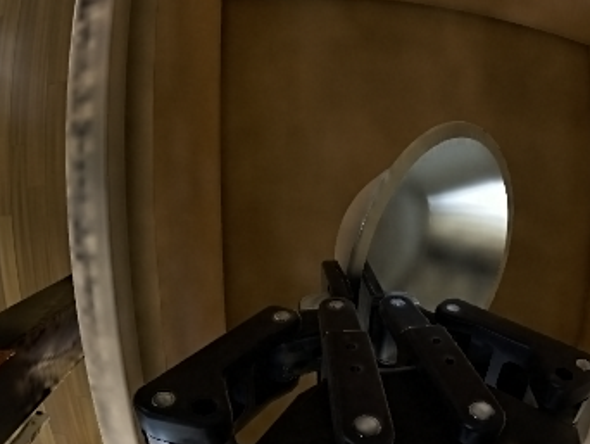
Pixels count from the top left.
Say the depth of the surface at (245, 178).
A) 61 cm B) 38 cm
B
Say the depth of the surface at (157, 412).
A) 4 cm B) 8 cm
B
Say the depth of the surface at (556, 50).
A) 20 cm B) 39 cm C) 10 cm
B
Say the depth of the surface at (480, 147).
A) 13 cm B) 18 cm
B
